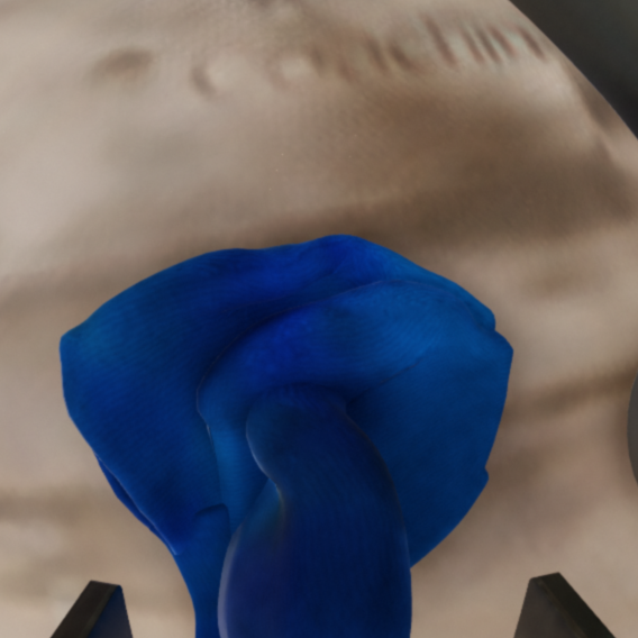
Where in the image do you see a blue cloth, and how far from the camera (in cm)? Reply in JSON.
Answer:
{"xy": [315, 499], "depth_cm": 8.9}

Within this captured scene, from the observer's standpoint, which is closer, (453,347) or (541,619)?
(541,619)

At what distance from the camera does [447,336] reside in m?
0.128

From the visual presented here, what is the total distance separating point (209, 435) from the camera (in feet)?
0.395

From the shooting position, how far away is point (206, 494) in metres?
0.126

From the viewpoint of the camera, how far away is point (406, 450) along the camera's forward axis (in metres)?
0.133

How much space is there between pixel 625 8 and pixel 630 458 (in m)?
0.152

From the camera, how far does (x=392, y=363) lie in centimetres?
12.8

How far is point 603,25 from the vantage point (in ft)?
0.221

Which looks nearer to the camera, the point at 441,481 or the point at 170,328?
the point at 170,328

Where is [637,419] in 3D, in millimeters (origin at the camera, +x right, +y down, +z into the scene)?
(116, 40, 149)

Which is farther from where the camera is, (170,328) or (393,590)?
(170,328)

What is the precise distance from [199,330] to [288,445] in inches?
1.52

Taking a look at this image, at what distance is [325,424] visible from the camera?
0.103m

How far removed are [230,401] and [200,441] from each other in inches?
0.66

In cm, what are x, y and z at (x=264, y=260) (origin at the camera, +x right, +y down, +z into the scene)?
(-1.4, -1.5, 12.2)

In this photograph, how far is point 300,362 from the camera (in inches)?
4.67

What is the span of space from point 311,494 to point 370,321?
51 millimetres
